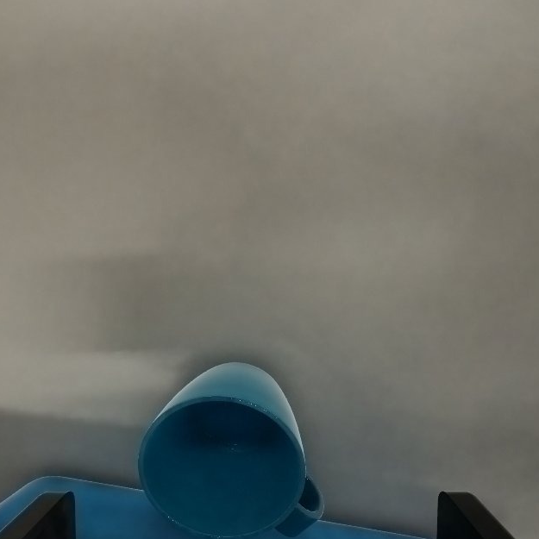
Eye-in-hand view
The breadth of the blue mug is about 2.3 inches.
The blue mug sits 6.1 inches from the camera.
